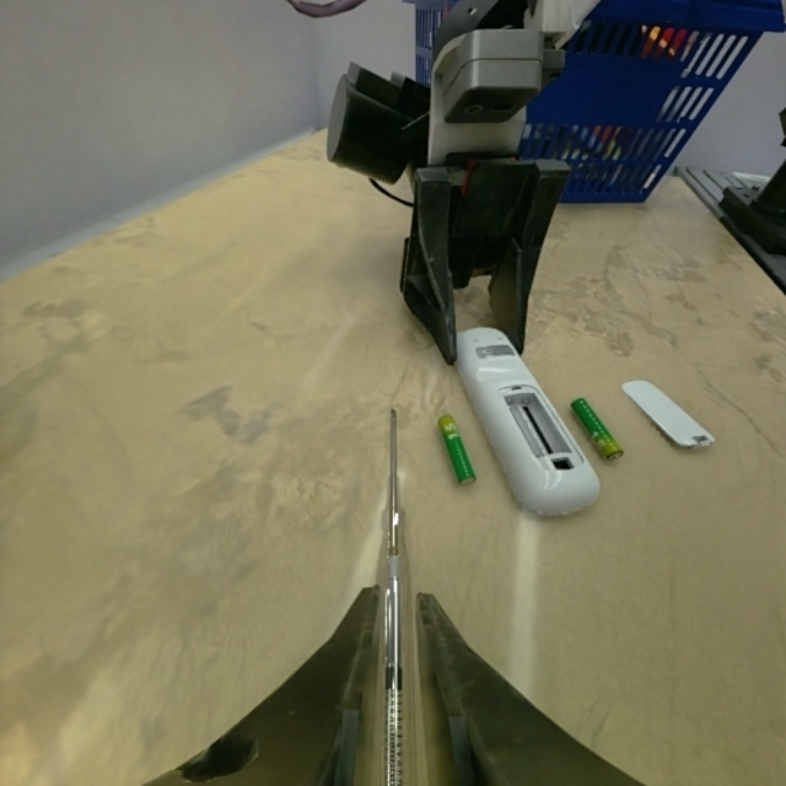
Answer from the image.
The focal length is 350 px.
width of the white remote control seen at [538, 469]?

About 4.4 cm.

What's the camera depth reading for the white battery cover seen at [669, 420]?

About 23.0 cm.

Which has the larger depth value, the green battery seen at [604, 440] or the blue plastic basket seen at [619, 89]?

The blue plastic basket.

